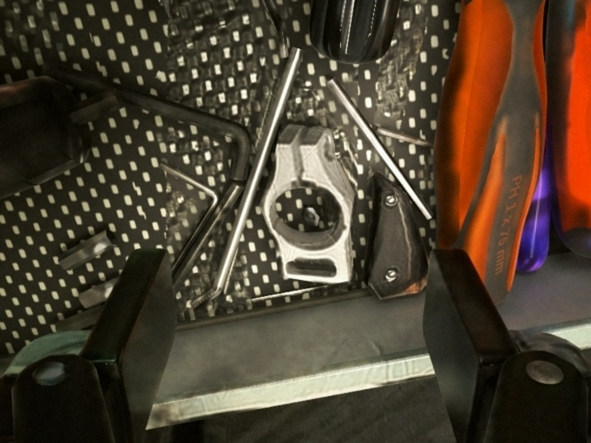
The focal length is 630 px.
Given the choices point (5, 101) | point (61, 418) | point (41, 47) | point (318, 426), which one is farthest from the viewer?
point (318, 426)

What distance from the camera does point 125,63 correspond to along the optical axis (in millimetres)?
201

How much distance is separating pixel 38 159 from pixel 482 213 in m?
0.132

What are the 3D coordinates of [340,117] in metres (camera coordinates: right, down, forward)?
(0.015, -0.035, 0.213)

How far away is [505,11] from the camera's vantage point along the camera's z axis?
0.176m

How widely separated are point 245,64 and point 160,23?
0.095 feet

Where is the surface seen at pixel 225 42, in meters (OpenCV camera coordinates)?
(-0.022, -0.057, 0.201)

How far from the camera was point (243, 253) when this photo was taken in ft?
0.759

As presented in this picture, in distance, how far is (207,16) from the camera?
197 millimetres

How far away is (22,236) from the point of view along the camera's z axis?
22.3 cm

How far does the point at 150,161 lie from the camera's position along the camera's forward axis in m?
0.215

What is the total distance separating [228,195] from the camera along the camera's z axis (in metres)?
0.217

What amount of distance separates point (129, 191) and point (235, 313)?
6.1cm

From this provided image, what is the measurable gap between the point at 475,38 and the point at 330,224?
81 millimetres

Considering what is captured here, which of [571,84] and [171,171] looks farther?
[171,171]

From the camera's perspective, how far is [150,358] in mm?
117

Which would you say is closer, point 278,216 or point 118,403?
point 118,403
